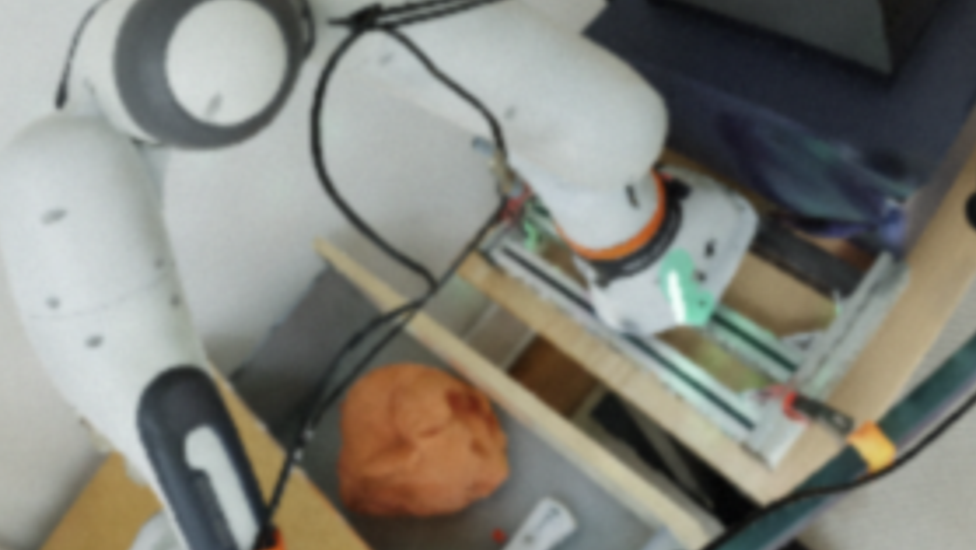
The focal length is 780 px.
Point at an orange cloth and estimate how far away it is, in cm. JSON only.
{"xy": [439, 457], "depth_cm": 103.3}
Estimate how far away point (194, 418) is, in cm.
45.7
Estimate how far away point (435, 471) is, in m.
1.041
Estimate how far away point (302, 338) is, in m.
1.339
